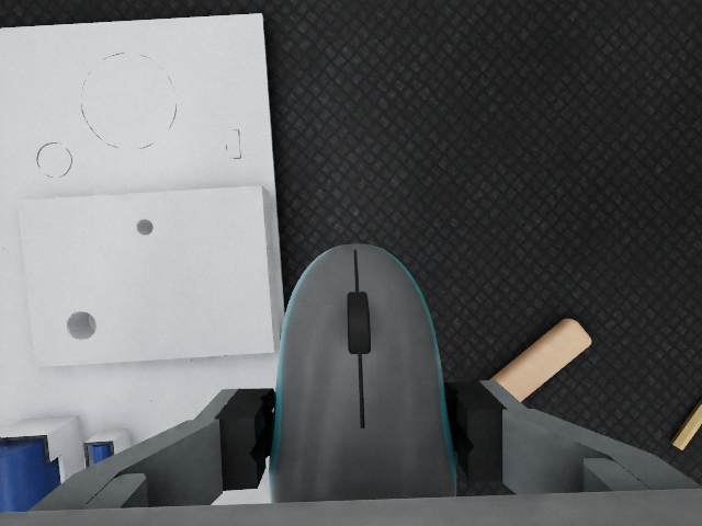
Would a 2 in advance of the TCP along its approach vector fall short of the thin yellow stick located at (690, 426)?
yes

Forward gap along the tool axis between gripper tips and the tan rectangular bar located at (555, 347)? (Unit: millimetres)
94 mm

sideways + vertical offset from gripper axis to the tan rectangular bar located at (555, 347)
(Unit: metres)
0.133 m right; 0.017 m down

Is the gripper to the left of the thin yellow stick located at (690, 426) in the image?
yes

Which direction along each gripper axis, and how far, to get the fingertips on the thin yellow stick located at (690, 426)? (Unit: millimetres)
235 mm right; 75 mm down; 101 mm forward

